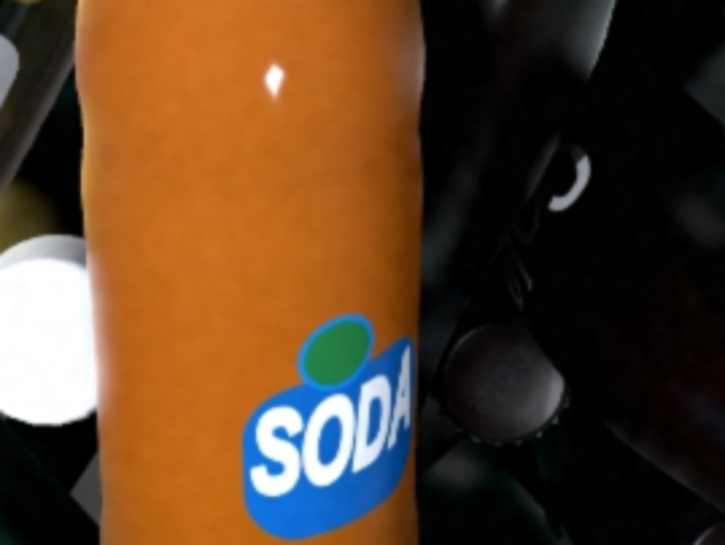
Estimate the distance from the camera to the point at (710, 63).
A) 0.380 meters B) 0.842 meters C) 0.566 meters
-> A) 0.380 meters
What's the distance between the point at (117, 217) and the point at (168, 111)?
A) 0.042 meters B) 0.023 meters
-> B) 0.023 meters
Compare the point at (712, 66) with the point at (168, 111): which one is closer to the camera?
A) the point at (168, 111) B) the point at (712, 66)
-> A) the point at (168, 111)
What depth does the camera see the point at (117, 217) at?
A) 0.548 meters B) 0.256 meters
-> B) 0.256 meters
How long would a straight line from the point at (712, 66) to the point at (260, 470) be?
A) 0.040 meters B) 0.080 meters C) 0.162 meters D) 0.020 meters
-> C) 0.162 meters
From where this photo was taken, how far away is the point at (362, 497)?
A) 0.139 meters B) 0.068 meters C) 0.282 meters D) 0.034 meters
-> C) 0.282 meters
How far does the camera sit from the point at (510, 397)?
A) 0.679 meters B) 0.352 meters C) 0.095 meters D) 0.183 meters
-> B) 0.352 meters
